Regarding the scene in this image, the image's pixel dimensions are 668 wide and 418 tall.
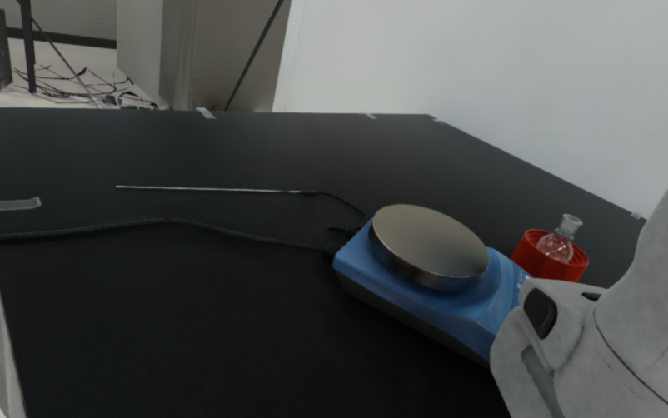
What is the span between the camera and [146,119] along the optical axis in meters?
0.733

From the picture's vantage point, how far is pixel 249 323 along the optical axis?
38.0 centimetres

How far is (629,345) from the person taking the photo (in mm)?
156

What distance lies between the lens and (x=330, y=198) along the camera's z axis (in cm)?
63.6

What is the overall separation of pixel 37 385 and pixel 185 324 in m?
0.105

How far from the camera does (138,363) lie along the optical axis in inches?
12.67

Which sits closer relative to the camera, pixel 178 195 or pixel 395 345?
pixel 395 345

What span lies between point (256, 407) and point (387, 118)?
3.273 ft

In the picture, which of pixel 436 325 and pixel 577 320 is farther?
pixel 436 325

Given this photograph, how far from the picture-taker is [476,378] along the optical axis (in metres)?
0.385

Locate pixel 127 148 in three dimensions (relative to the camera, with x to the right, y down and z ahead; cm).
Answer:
(-32.1, -9.6, 61.9)

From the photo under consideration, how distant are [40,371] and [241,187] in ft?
1.119

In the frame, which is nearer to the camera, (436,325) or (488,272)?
(436,325)

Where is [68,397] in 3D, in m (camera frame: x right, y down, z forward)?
(-0.184, 0.131, 0.289)

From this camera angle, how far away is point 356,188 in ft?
2.271

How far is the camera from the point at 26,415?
10.87 inches

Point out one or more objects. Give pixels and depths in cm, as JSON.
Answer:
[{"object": "blue hotplate stirrer", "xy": [436, 289], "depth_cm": 40.2}]
